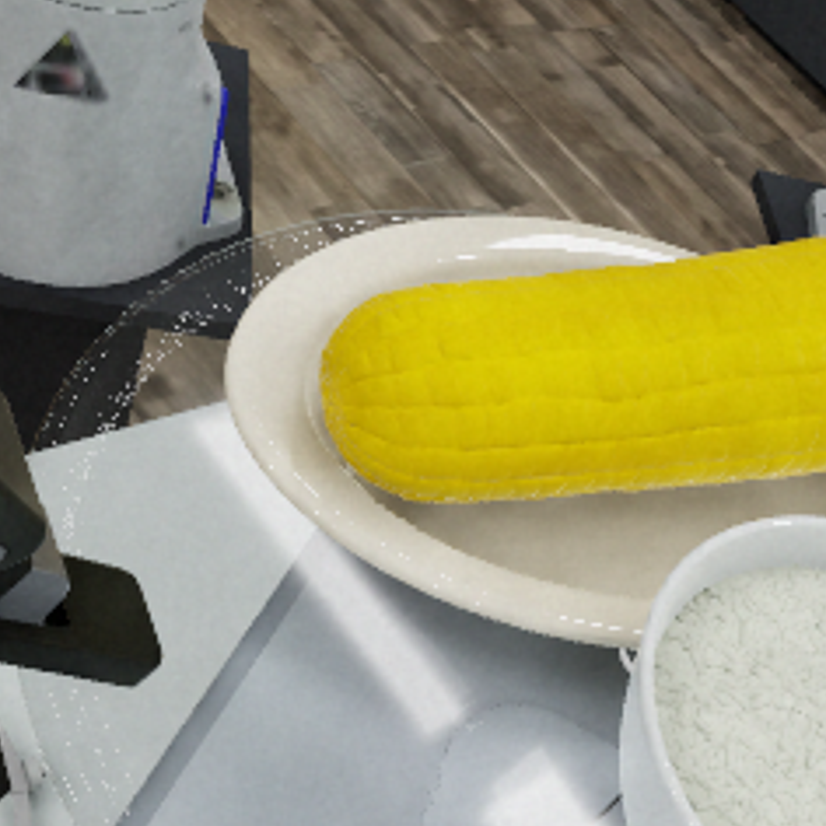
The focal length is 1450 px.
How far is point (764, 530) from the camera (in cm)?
27.8
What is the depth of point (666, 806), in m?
0.23
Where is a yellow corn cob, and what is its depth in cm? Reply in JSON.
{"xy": [509, 379], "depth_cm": 29.0}
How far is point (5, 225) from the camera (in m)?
0.66
